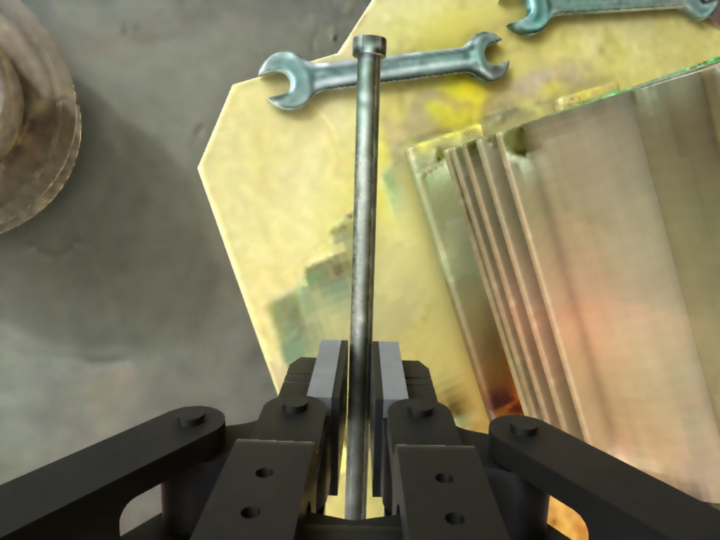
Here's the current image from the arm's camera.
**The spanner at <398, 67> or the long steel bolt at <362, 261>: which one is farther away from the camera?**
spanner

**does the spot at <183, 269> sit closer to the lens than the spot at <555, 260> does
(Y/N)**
N

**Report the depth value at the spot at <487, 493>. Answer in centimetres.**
8.3

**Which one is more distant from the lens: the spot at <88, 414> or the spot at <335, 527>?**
spot at <88, 414>

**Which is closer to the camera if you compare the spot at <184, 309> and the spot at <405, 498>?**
spot at <405, 498>

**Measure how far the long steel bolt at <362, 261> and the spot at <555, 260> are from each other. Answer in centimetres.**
5.7

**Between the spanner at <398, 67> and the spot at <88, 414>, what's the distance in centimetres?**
18.2

